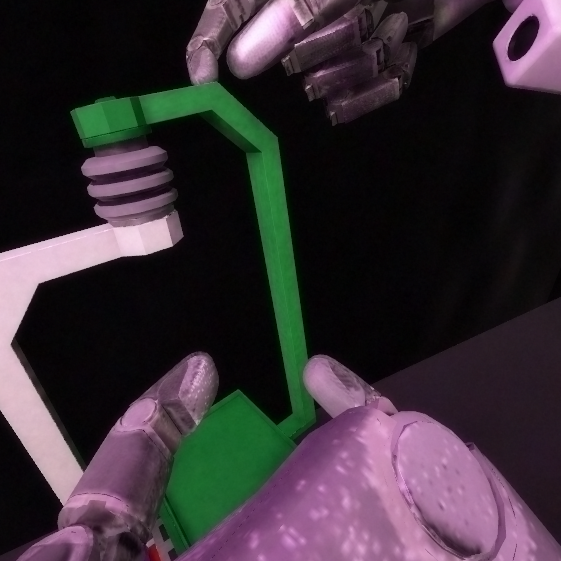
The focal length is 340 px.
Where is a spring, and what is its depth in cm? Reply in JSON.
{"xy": [120, 192], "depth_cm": 14.4}
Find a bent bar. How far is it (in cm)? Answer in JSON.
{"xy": [16, 271], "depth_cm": 14.2}
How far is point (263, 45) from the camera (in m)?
0.139
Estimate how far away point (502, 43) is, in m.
0.172
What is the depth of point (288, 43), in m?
0.139
